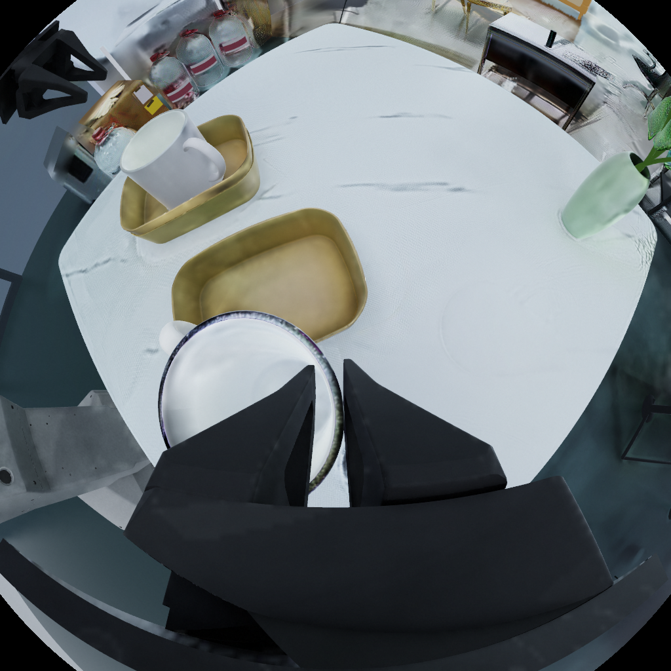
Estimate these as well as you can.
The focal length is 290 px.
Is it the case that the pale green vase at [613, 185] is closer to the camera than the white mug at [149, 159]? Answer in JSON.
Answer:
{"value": true}
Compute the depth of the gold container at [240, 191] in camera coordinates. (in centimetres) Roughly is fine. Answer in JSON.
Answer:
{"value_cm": 26}
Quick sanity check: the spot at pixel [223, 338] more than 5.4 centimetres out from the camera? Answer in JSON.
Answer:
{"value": true}
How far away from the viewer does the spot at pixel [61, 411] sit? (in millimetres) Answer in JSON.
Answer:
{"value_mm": 436}
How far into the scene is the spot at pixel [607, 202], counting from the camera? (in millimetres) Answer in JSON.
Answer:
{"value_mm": 165}
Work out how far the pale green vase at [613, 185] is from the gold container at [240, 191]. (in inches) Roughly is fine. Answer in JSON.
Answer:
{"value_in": 14}
